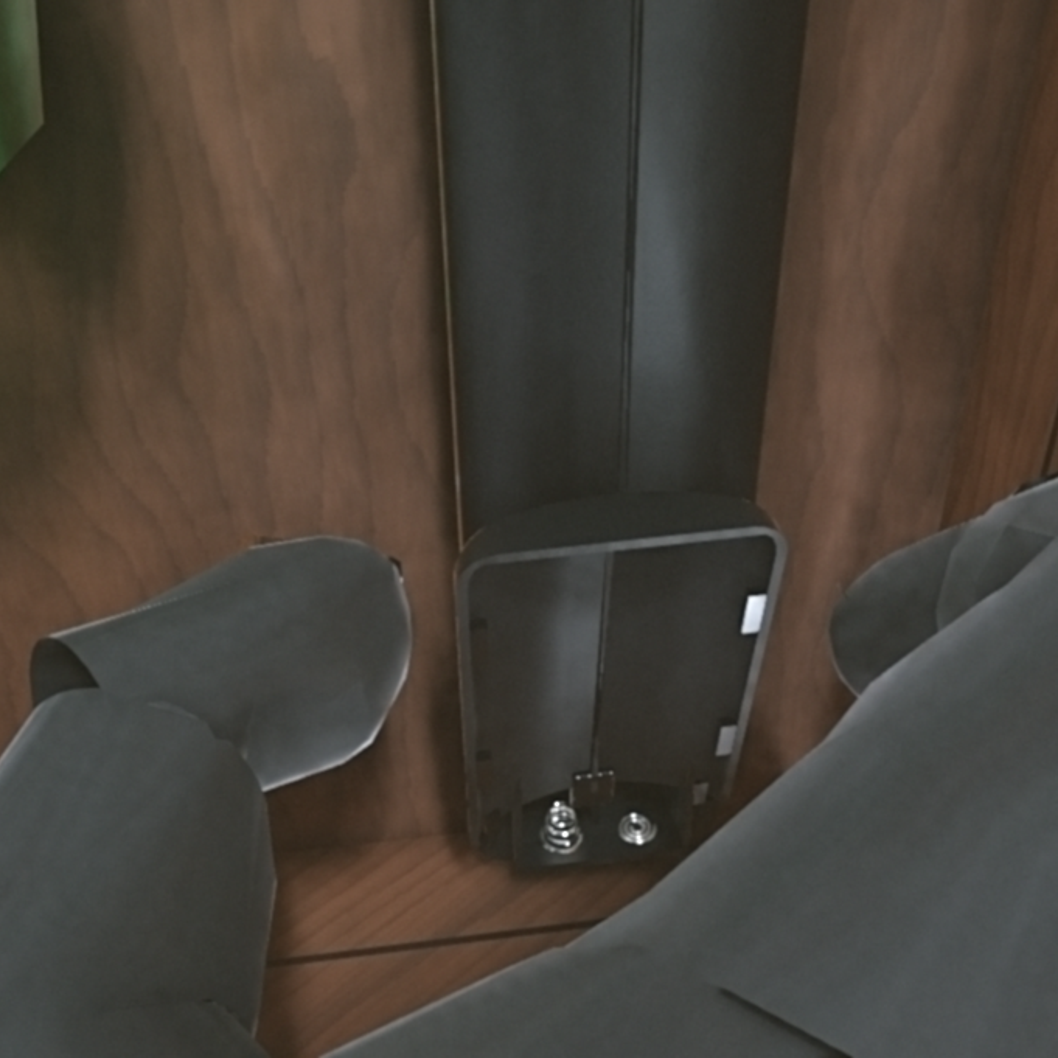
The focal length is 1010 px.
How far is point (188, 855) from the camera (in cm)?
6.8
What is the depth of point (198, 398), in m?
0.117
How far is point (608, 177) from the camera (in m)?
0.095
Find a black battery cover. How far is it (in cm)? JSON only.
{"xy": [589, 608], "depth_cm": 11.8}
